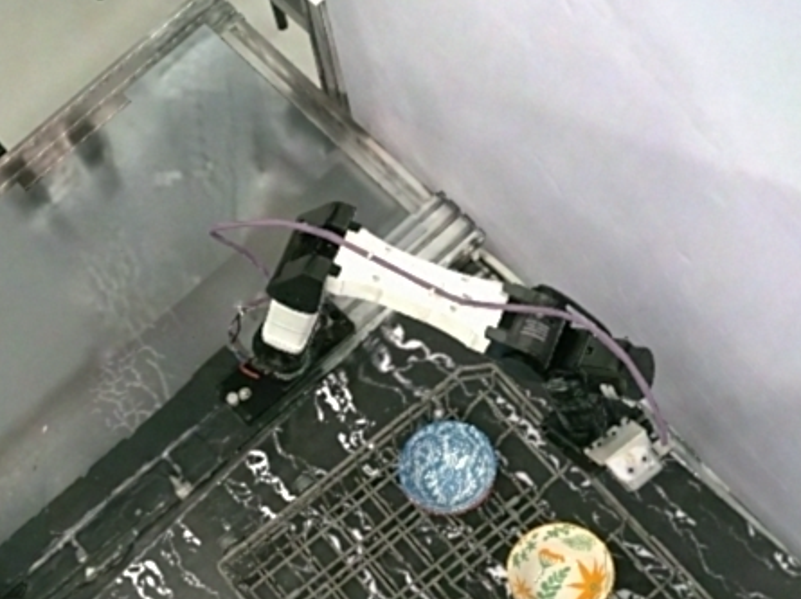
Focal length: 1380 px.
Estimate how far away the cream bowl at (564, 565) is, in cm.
160.1
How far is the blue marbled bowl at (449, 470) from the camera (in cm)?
169.6
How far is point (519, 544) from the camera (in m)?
1.664
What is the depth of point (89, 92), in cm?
208.8
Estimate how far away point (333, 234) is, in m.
1.406
